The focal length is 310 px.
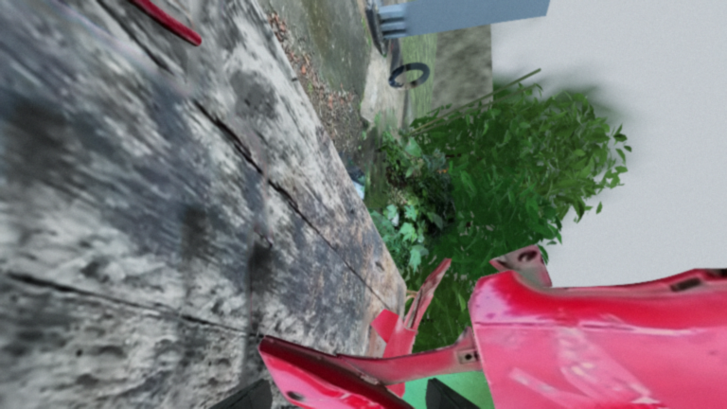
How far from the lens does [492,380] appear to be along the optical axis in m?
0.260

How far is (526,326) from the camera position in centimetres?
23.0

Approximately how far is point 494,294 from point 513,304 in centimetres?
1.4

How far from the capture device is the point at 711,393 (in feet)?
0.581

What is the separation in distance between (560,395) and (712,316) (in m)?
0.109

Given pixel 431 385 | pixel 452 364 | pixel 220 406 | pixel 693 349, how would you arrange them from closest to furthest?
1. pixel 220 406
2. pixel 431 385
3. pixel 693 349
4. pixel 452 364

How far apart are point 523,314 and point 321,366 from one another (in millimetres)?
177

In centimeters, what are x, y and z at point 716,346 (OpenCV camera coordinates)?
(19.9, 8.0, 17.3)

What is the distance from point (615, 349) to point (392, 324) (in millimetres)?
515

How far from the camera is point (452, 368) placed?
10.52 inches

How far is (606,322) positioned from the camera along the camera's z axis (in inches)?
7.91

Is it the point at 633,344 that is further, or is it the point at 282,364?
the point at 282,364

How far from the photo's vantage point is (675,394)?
185 millimetres

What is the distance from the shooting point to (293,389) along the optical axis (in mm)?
289

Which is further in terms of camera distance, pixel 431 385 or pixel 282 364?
pixel 282 364

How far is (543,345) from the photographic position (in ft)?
0.739

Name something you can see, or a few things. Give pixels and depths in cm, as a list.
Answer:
- red plastic fairing (401,345): 69.1 cm
- thin red strip (152,15): 18.1 cm

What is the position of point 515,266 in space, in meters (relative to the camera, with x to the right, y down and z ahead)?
(0.125, 0.051, 0.252)
